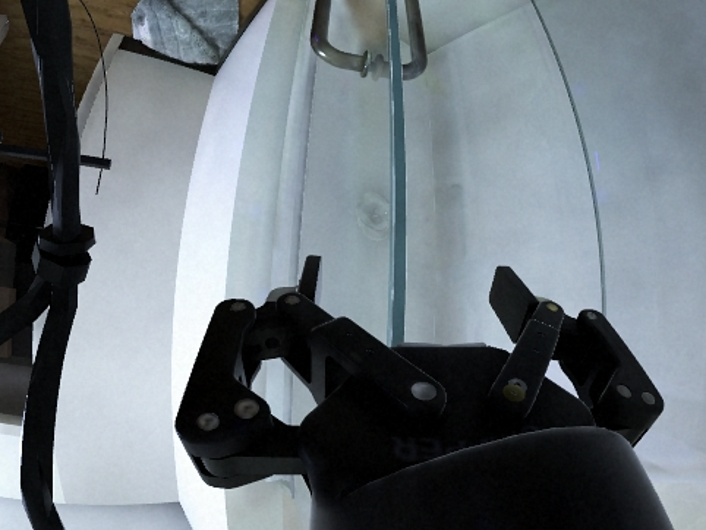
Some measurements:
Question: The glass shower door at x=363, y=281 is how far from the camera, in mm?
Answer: 265 mm.

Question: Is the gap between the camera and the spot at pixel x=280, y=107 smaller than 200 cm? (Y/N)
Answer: Y.

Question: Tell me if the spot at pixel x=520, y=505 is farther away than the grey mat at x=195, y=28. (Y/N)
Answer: N.

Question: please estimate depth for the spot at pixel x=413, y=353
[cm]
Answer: 10 cm.

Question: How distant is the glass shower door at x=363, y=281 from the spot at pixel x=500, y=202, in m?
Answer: 1.12 m.

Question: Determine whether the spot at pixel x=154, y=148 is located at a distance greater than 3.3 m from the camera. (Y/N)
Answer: N.

